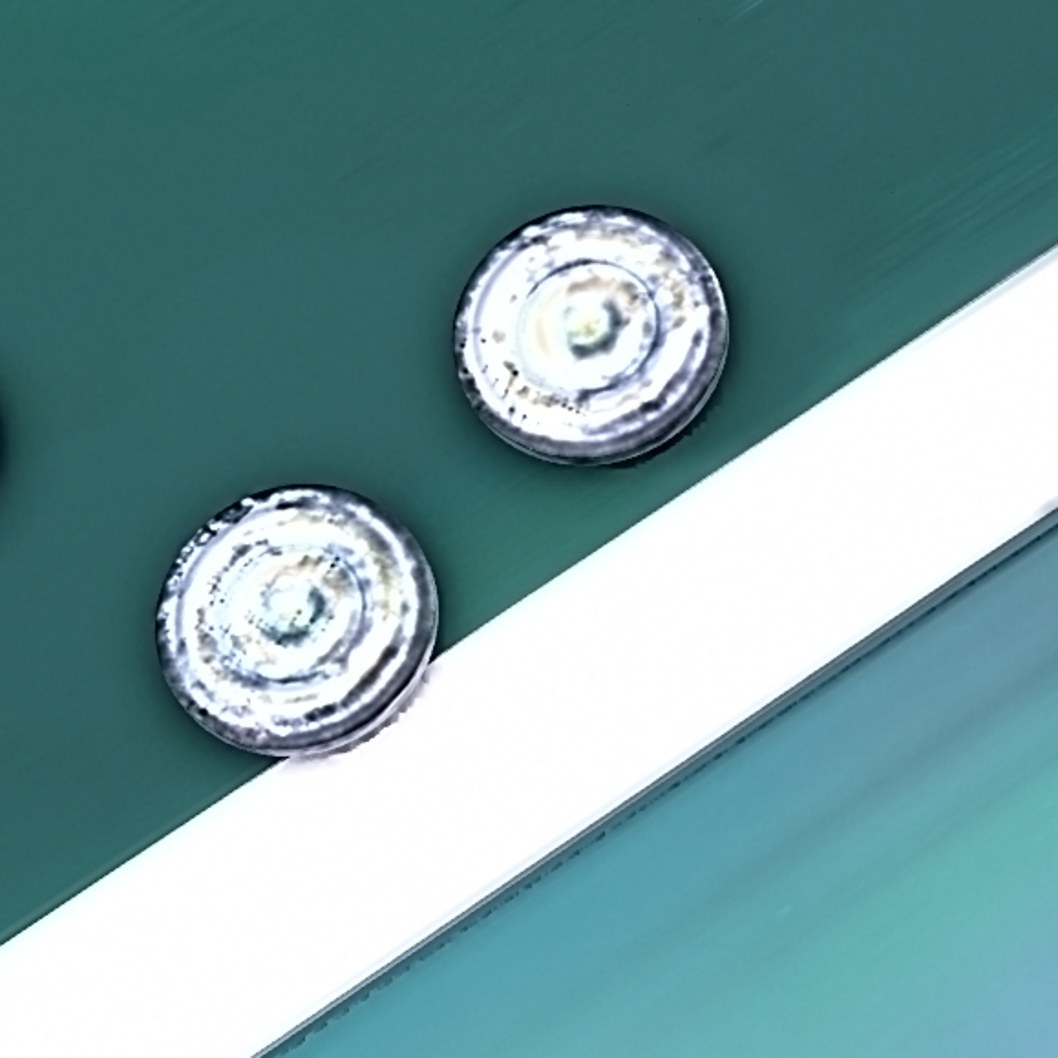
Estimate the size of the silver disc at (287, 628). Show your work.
Actual size: about 4.7 cm
Endpoints: (195, 721), (398, 518)
Size in pixels = sqrt((398 - 195)^2 + (721 - 518)^2) = 287 px
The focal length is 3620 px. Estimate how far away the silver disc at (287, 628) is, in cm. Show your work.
Depth = focal length * actual size / size in pixels = 3620 * 4.7 / 287 = 59.3 cm
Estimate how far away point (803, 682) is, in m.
0.600
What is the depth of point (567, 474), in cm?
61.7
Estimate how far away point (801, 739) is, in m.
0.601
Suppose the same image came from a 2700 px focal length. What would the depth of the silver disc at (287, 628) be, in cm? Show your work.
Depth = focal length * actual size / size in pixels = 2700 * 4.7 / 287 = 44.2 cm
